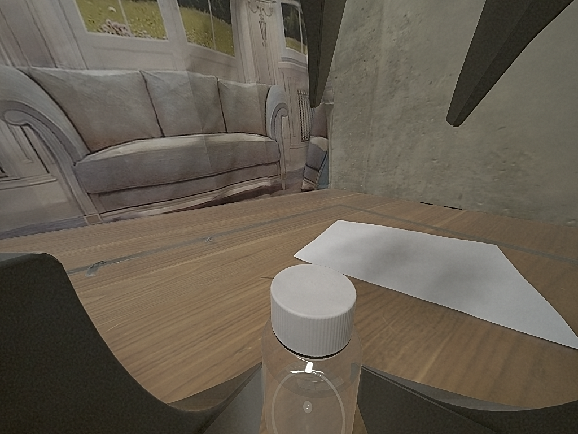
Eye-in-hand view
Question: Depth reading at the white paper @ 364,250?
[A] 12 inches
[B] 19 inches
Answer: A

Question: Out of pixel 574,378 and pixel 86,337, which one is the farther away?
[A] pixel 574,378
[B] pixel 86,337
Answer: A

Question: What distance is pixel 144,277 from the camera at?
[A] 15 inches
[B] 10 inches
Answer: B

Question: Distance of pixel 542,394 from the lens? Answer in inches. Round it.
Answer: 5 inches

Question: Report the point-to-point distance between the white paper @ 364,250 and pixel 574,378.
[A] 17 inches
[B] 37 inches
[C] 8 inches
[D] 80 inches
Answer: C

Question: Estimate how far pixel 507,52 lies from pixel 369,360 in the physical scene.
[A] 8 inches
[B] 16 inches
[C] 69 inches
[D] 33 inches
Answer: A

